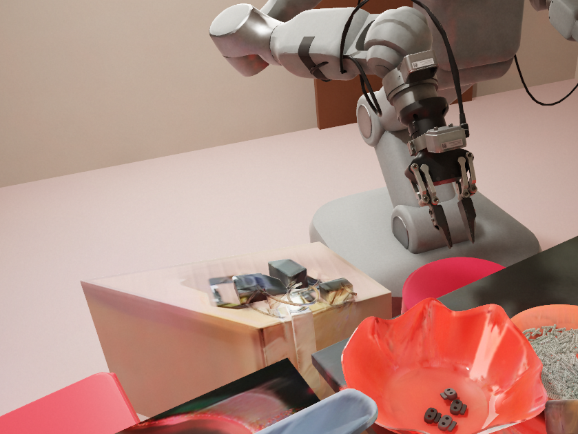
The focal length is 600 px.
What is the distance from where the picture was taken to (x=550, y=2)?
4.698 feet

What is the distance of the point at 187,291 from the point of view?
4.335 ft

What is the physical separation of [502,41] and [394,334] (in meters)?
0.766

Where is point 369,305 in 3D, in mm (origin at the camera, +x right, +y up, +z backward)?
(169, -185, -1247)

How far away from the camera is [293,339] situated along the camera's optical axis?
122.8 centimetres

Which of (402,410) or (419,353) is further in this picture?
(419,353)

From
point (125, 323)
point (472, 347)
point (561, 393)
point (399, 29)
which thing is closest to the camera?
point (561, 393)

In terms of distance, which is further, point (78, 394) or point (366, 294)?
point (366, 294)

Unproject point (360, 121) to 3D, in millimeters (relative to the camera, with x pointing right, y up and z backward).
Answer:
(210, 280, -1744)

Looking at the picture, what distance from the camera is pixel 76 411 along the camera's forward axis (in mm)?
1039

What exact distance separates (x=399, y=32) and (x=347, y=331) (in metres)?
0.667

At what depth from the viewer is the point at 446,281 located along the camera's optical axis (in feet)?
4.175

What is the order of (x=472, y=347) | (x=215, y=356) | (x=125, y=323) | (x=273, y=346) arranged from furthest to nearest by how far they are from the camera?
(x=125, y=323) → (x=215, y=356) → (x=273, y=346) → (x=472, y=347)

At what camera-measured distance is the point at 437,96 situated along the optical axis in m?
0.802

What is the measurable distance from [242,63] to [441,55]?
16.74 inches

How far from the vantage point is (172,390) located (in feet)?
4.746

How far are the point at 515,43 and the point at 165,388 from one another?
3.672ft

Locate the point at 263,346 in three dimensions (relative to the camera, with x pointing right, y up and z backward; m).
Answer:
(-0.051, -0.261, -1.214)

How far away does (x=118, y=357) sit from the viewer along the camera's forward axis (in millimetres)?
1485

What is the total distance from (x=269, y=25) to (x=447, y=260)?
2.150ft

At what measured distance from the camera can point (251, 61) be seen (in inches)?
43.24

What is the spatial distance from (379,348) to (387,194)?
1198mm
